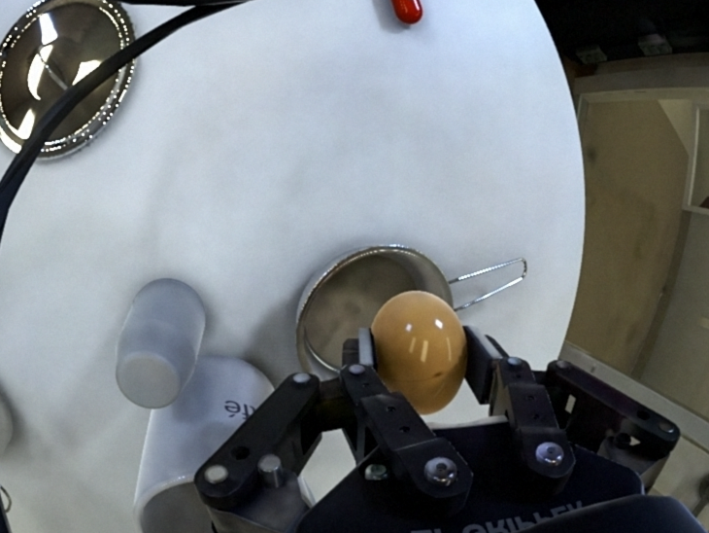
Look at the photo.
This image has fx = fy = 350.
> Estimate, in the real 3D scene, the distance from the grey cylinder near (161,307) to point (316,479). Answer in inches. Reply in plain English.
Measured point to point, the grey cylinder near (161,307) and point (316,479) are 7.6 inches apart.
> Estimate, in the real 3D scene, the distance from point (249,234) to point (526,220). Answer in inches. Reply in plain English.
Measured point to point, point (249,234) and point (526,220) are 8.1 inches apart.
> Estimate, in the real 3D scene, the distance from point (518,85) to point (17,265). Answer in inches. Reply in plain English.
Measured point to point, point (518,85) and point (17,265) are 14.0 inches apart.
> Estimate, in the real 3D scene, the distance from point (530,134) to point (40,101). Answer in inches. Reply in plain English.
Measured point to point, point (530,134) and point (40,101) are 12.8 inches apart.
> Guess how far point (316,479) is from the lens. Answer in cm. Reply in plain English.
Point (316,479) has a depth from the camera of 24.9 centimetres.
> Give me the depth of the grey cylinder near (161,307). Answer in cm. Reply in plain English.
From where the picture was taken, the grey cylinder near (161,307) is about 14.2 centimetres away.
